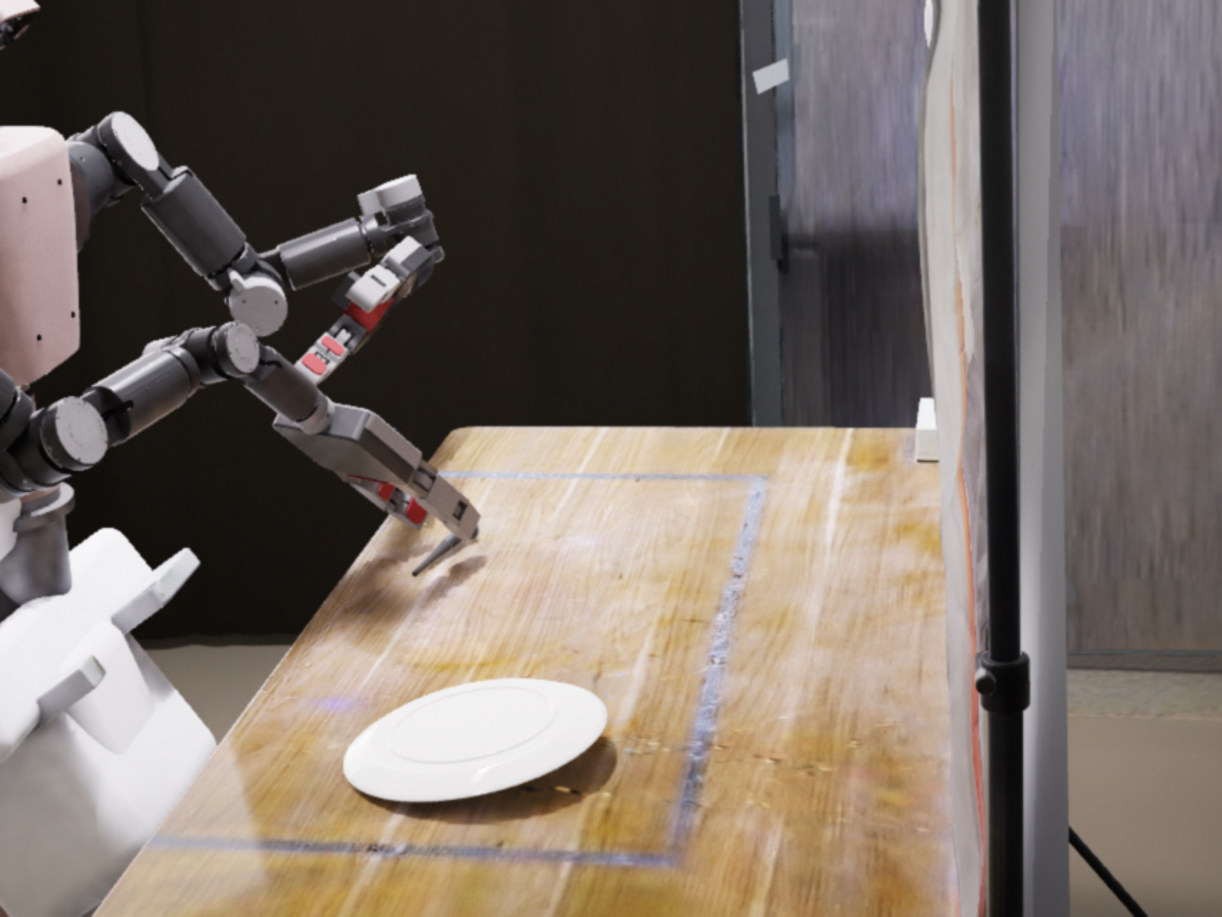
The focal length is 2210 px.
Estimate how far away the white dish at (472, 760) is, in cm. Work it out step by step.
Physical span: about 25.9 cm
Opposite edges: (343, 765), (606, 712)
Span in the image = sqrt((606 - 343)^2 + (765 - 712)^2) = 268 px
Distance = focal length * physical span / span in the image = 2210 * 25.9 / 268 = 213.6 cm
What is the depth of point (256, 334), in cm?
292.7
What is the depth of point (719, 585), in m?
2.535
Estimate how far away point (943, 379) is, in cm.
159.2
